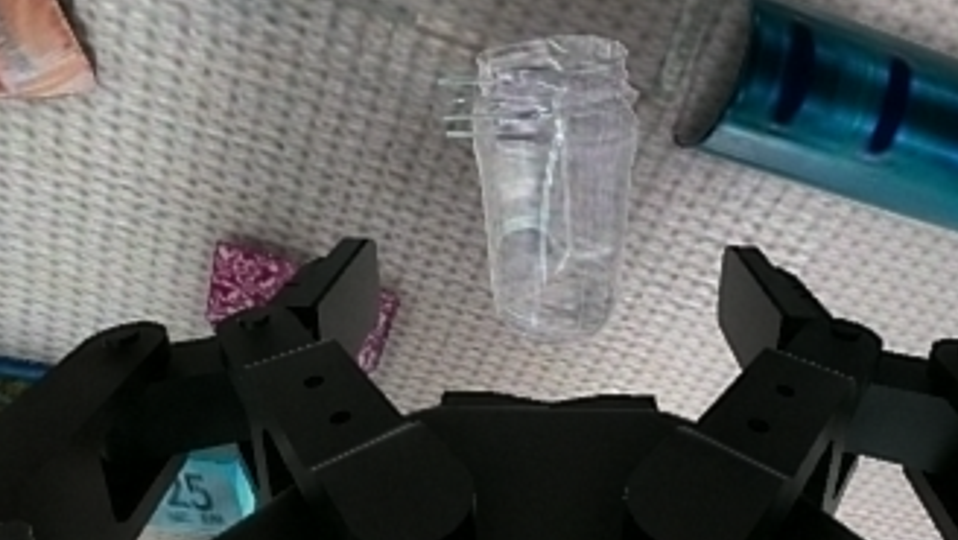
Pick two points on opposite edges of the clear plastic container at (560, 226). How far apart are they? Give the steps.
True span ≈ 12.2 cm
Edge pixels: (529, 38), (579, 341)
Apparent span = √((579 - 529)² + (341 - 38)²) = 307 px
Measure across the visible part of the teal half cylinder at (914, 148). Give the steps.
True span ≈ 6.4 cm
Edge pixels: (893, 212), (946, 54)
Apparent span = √((946 - 893)² + (212 - 54)²) = 167 px
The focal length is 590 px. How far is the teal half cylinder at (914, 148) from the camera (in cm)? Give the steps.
Distance from the camera = focal length × true span / apparent span = 590 × 6.4 / 167 = 22.6 cm
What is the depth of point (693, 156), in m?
0.262
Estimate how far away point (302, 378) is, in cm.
7.8
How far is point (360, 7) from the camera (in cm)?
23.3
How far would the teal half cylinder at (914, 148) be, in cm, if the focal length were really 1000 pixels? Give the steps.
Distance from the camera = focal length × true span / apparent span = 1000 × 6.4 / 167 = 38.3 cm
